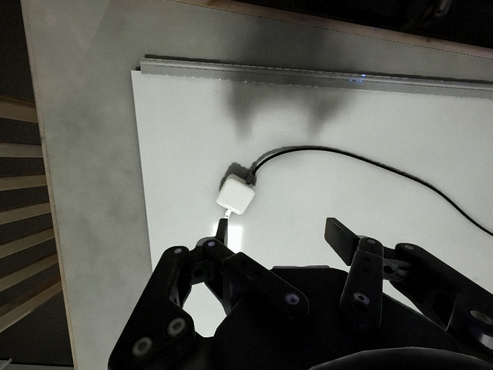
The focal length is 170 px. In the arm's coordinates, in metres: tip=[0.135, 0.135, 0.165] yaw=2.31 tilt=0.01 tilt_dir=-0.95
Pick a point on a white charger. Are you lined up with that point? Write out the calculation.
White charger: pixel (235, 196)
Going straight down, the gripper lands at: (261, 190)
Gap right in the picture ~ -0.039 m
Gap up in the picture ~ 0.000 m
Picture right, in the arm's axes = (cos(yaw), sin(yaw)) = (cos(2.31), sin(2.31)) = (-0.674, 0.739)
Picture up, in the arm's axes = (-sin(yaw), cos(yaw)) = (-0.739, -0.674)
Move = gap right * picture right + gap up * picture up = -0.039 * (-0.674, 0.739) + 0.000 * (-0.739, -0.674) = (0.026, -0.029) m
Target = tip + move = (0.135, 0.135) + (0.026, -0.029) = (0.161, 0.106) m
Length of the move = sqrt(0.026**2 + (-0.029)**2) = 0.039 m
Lined up (within 0.02 m)? 0.039 >= 0.02, so no
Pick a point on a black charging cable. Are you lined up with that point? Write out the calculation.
Black charging cable: pixel (332, 149)
Going straight down, the gripper lands at: (261, 190)
Gap right in the picture ~ 0.100 m
Gap up in the picture ~ 0.063 m
Picture right, in the arm's axes = (cos(yaw), sin(yaw)) = (cos(2.31), sin(2.31)) = (-0.674, 0.739)
Picture up, in the arm's axes = (-sin(yaw), cos(yaw)) = (-0.739, -0.674)
Move = gap right * picture right + gap up * picture up = 0.100 * (-0.674, 0.739) + 0.063 * (-0.739, -0.674) = (-0.114, 0.031) m
Target = tip + move = (0.135, 0.135) + (-0.114, 0.031) = (0.021, 0.166) m
Length of the move = sqrt((-0.114)**2 + 0.031**2) = 0.118 m
Lined up (within 0.02 m)? 0.118 >= 0.02, so no
